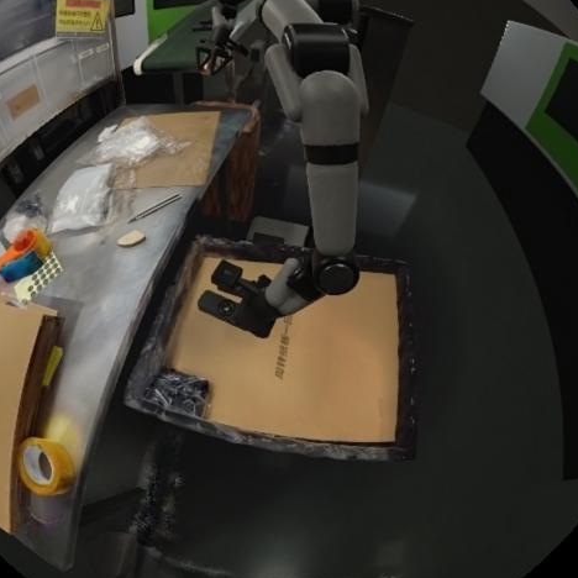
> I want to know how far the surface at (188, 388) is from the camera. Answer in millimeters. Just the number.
532
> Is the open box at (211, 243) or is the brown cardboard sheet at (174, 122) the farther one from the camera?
brown cardboard sheet
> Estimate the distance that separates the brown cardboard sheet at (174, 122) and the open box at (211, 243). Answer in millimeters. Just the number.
629
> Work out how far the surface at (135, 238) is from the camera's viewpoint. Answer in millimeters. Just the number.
575
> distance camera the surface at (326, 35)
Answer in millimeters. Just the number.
201
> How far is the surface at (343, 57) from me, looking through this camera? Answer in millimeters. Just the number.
217
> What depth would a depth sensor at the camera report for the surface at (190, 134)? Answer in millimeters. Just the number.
859
